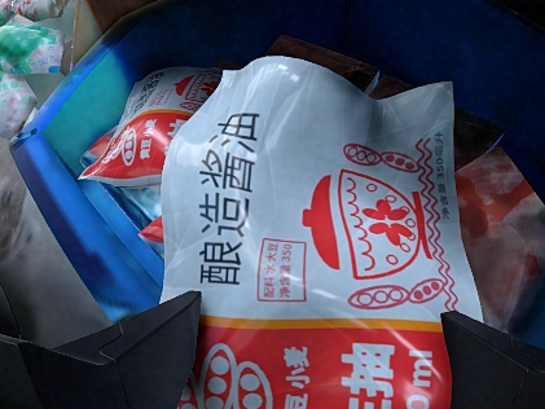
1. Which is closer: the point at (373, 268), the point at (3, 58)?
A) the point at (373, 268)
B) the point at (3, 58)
A)
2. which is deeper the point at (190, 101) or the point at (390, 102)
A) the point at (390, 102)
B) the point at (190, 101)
B)
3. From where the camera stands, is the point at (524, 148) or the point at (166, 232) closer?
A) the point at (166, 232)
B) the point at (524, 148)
A)
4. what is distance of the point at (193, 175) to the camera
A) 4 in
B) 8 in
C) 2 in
A)
